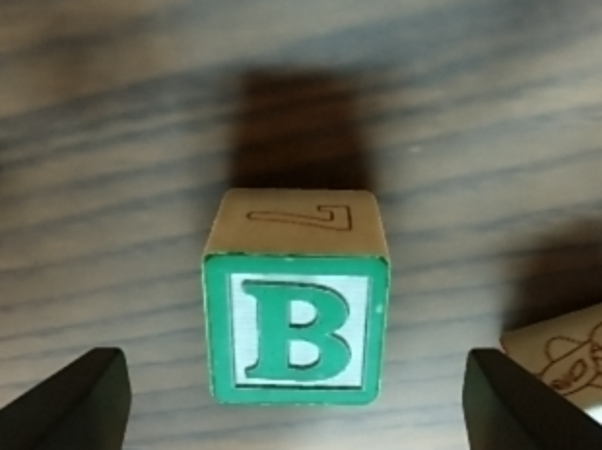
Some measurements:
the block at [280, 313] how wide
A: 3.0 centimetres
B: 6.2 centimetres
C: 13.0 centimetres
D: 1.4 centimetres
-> A
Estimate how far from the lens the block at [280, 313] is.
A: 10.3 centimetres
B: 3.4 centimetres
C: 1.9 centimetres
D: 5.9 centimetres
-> A
